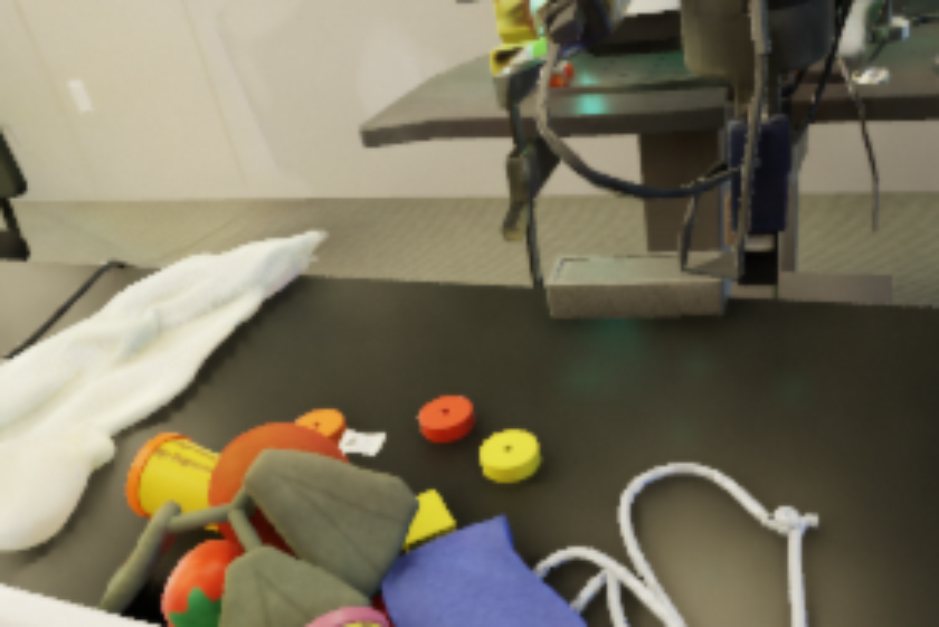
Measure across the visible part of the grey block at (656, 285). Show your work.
Real size: about 12.7 cm
Edges: (546, 285), (726, 285)
Apparent size = 726 - 546 = 180 px
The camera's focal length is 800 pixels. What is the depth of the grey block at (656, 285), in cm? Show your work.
Distance from the camera = focal length * real size / apparent size = 800 * 12.7 / 180 = 56.4 cm
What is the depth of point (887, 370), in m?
0.48
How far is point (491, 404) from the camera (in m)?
0.52
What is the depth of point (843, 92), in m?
0.63
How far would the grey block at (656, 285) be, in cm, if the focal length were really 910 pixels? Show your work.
Distance from the camera = focal length * real size / apparent size = 910 * 12.7 / 180 = 64.2 cm
